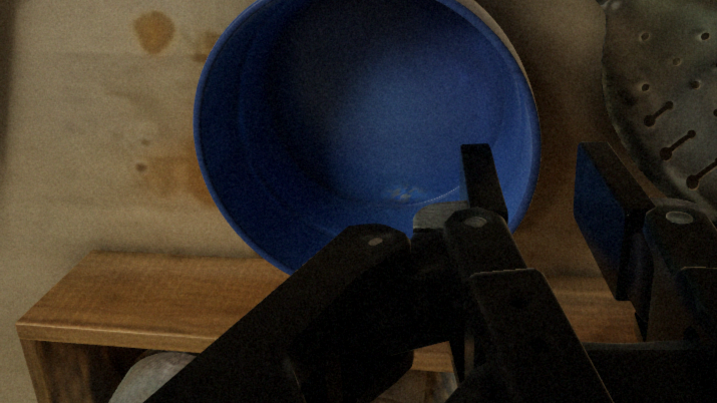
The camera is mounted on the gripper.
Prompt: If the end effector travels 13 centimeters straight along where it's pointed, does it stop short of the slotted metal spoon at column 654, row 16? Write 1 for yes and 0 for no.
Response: 0

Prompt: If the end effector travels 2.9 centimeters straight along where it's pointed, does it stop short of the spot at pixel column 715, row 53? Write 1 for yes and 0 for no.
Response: 1

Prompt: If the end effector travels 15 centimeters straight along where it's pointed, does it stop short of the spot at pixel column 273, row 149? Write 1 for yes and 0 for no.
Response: 0

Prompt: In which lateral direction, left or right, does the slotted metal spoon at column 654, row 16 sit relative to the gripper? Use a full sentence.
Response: Relative to the end effector, the slotted metal spoon at column 654, row 16 falls on the right.

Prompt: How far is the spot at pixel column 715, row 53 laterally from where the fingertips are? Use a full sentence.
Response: The left-right offset of the spot at pixel column 715, row 53 with respect to the end effector is 0.071 meters right.

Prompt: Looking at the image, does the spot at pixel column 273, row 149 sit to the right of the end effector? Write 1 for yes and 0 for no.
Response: 0

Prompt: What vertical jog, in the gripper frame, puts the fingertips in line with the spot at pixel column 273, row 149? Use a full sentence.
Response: The up/down move of the end effector in its own frame that lines it up with the spot at pixel column 273, row 149 is 0.027 meters down.

